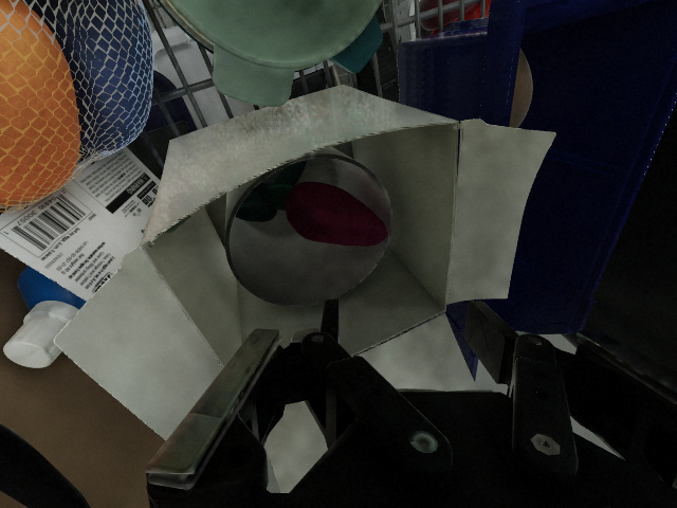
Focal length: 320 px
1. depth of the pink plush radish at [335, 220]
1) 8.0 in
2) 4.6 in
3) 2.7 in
1) 8.0 in
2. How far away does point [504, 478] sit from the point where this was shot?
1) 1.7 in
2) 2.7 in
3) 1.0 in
2) 2.7 in
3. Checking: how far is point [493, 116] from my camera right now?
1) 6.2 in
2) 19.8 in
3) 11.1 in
1) 6.2 in
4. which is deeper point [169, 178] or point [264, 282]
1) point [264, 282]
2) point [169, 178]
1) point [264, 282]
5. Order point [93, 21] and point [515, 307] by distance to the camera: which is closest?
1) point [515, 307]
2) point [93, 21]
2) point [93, 21]
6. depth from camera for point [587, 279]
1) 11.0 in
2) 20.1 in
1) 11.0 in
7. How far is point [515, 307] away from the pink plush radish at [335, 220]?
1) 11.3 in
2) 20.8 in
1) 11.3 in
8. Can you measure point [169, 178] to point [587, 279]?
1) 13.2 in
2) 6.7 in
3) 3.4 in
1) 13.2 in
